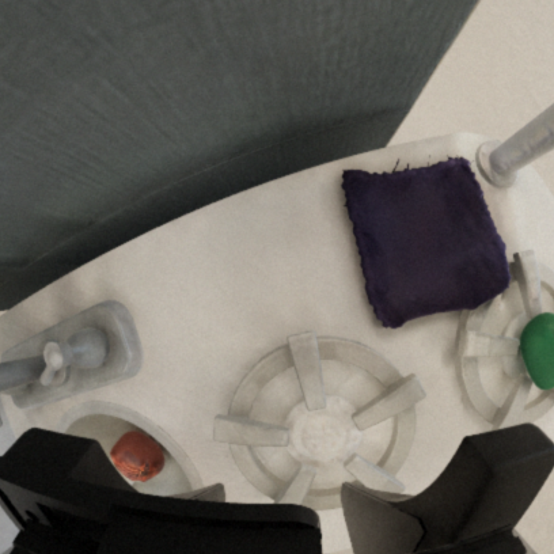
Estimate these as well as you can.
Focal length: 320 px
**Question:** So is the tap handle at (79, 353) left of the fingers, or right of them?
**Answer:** Left

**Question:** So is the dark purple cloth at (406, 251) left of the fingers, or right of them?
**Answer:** Right

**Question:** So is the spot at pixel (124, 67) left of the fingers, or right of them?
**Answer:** Left

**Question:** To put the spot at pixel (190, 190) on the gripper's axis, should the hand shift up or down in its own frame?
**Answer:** Up

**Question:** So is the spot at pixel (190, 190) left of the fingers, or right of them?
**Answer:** Left

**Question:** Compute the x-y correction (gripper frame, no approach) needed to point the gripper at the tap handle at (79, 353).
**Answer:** Left: 12.8 centimetres and up: 5.2 centimetres

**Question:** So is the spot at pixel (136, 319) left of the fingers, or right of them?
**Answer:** Left

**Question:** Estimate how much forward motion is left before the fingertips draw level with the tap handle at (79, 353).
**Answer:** About 4.8 centimetres

